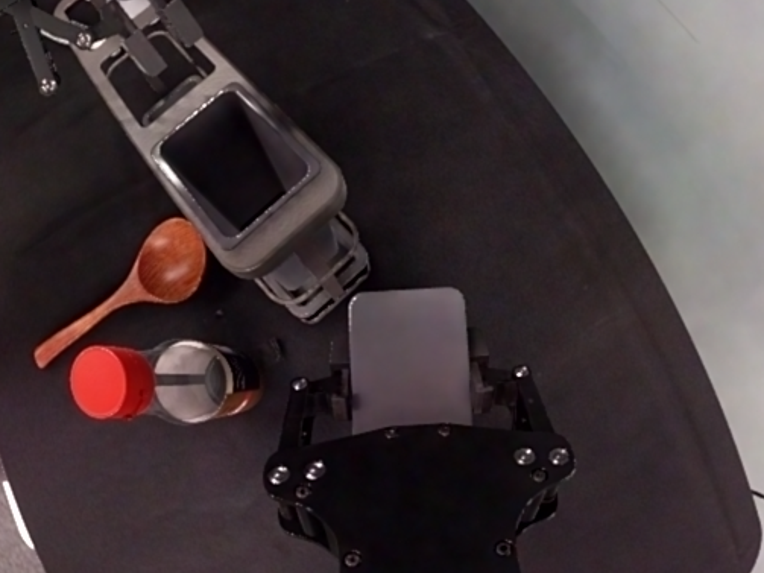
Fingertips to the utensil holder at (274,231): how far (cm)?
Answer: roughly 7.2cm
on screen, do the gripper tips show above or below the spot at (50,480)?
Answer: above
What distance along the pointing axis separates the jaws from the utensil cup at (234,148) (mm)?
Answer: roughly 80mm
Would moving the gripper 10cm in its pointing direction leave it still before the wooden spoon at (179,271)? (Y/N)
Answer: Y
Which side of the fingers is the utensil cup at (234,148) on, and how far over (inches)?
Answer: 3.4in left
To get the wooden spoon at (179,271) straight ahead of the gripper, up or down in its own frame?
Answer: down
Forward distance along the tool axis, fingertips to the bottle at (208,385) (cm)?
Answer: roughly 1.5cm
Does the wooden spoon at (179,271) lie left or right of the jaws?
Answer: left
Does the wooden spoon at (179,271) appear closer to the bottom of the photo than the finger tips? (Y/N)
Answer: N
